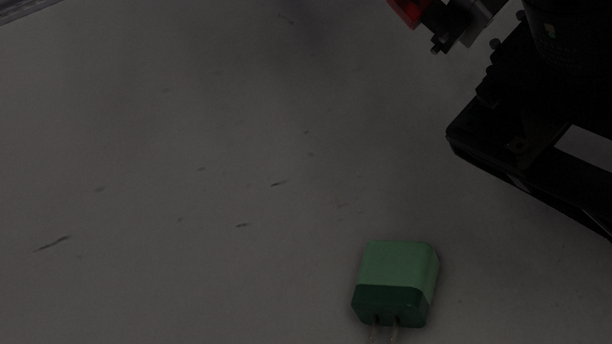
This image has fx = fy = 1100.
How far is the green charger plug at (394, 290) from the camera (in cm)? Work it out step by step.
Actual size ≈ 4.5 cm
Edge pixels: (355, 282), (431, 299)
Size in pixels = √((431 - 355)² + (299 - 282)²) = 78 px
Distance from the camera = focal length × actual size / size in pixels = 1100 × 4.5 / 78 = 63.5 cm
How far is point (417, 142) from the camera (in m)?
0.711
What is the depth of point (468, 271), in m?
0.648
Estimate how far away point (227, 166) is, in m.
0.740
